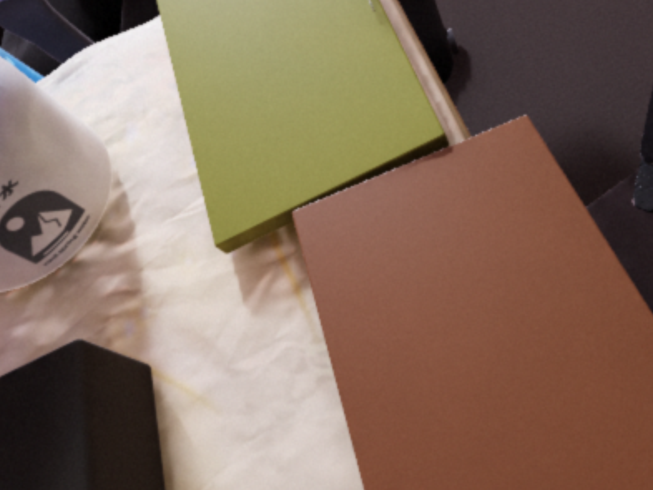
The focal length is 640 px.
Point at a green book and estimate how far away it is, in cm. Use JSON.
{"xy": [329, 90], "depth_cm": 34.7}
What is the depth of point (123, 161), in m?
0.387
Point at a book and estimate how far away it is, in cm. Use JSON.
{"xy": [564, 392], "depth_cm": 23.9}
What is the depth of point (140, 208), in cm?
36.6
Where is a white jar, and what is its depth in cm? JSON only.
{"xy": [22, 198], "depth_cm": 31.1}
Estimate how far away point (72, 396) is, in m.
0.256
